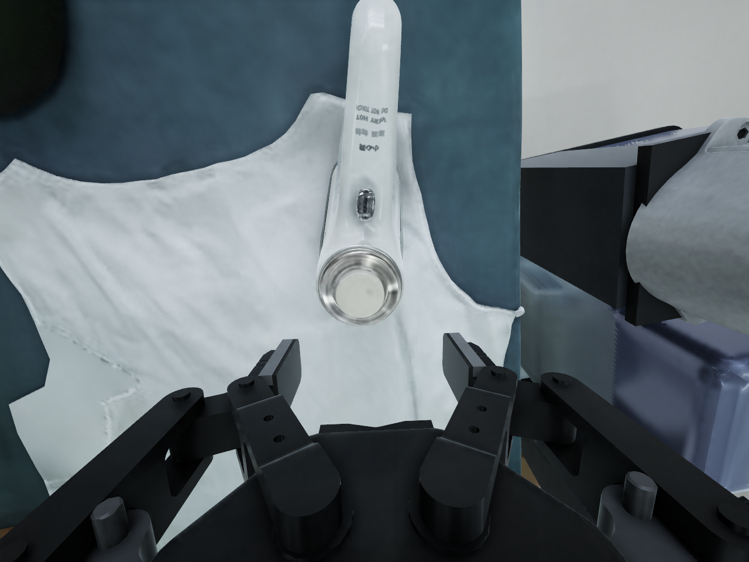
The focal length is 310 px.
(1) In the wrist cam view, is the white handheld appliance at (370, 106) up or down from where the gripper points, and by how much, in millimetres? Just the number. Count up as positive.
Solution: +125
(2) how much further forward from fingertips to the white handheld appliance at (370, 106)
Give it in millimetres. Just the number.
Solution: 46
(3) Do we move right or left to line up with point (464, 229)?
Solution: right
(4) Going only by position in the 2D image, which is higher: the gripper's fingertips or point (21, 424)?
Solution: the gripper's fingertips
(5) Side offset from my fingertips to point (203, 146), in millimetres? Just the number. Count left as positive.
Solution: +135
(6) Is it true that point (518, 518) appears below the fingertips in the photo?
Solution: yes
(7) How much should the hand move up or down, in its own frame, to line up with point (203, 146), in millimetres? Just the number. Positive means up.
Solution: +121
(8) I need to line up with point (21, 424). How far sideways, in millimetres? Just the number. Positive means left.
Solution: +379
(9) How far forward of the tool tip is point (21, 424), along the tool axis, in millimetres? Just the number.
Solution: 170
